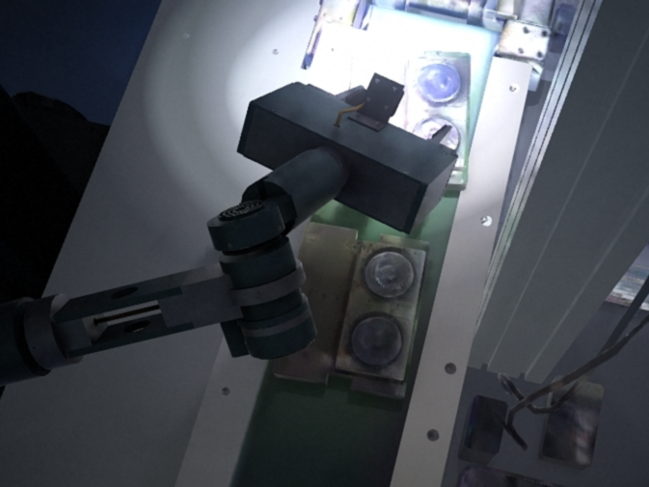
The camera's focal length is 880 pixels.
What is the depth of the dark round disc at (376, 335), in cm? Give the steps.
Physical span ≈ 4.5 cm
Edge pixels: (376, 316), (376, 364)
Span in pixels = 364 − 316 = 48 px
Depth = focal length × physical span ÷ span in pixels = 880 × 4.5 ÷ 48 = 82.5 cm
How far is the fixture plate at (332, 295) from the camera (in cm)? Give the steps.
Physical span ≈ 13.2 cm
Edge pixels: (339, 376), (364, 240)
Span in pixels = √((364 − 339)² + (376 − 240)²) = 138 px
Depth = focal length × physical span ÷ span in pixels = 880 × 13.2 ÷ 138 = 84.2 cm
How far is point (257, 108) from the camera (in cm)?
65.9
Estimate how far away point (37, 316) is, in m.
0.55
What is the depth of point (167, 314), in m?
0.55
